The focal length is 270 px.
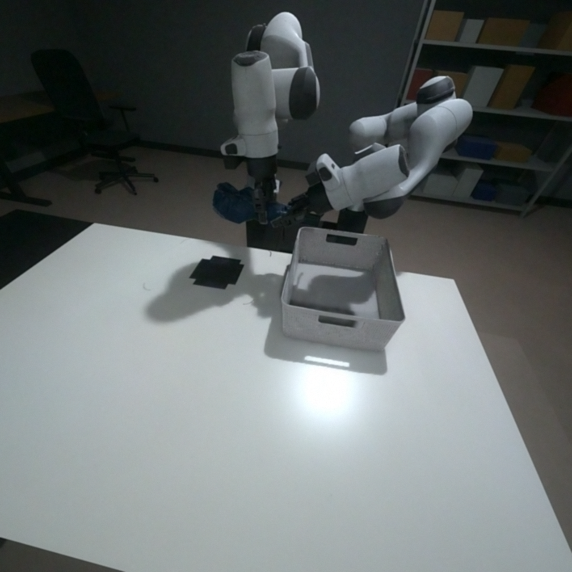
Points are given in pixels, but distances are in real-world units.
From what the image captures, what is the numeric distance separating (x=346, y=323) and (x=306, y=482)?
37.9cm

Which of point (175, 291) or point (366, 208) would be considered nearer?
point (366, 208)

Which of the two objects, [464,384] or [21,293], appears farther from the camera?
[21,293]

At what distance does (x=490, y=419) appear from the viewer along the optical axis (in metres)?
0.564

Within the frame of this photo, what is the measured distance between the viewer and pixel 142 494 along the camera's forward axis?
0.439m

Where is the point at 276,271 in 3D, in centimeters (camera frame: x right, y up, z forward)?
(-3.2, 4.9, 87.6)

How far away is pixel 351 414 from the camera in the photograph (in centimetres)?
55.4

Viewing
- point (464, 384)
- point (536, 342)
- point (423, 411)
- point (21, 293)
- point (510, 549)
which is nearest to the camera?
point (510, 549)

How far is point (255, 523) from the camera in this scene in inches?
16.61

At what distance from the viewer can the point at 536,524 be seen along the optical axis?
442mm

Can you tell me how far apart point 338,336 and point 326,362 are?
68 mm

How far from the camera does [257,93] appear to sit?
522 millimetres

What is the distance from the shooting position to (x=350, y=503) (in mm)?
448

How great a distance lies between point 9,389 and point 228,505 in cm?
50.9

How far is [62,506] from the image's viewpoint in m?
0.423

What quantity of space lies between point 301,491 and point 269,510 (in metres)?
0.059

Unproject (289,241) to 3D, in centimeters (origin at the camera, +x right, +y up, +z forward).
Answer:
(2.2, 26.2, 155.7)

